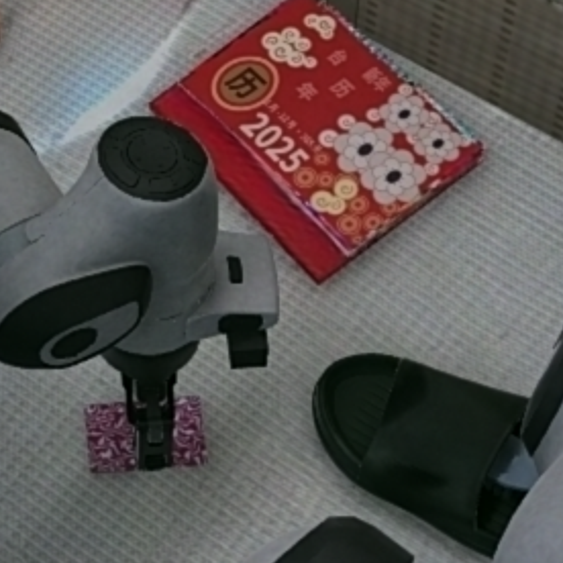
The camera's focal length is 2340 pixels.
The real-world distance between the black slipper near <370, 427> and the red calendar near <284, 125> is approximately 0.3 meters.
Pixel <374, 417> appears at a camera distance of 1.8 meters.
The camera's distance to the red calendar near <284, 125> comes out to 1.9 meters.
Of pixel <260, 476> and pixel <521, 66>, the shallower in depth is pixel <260, 476>.
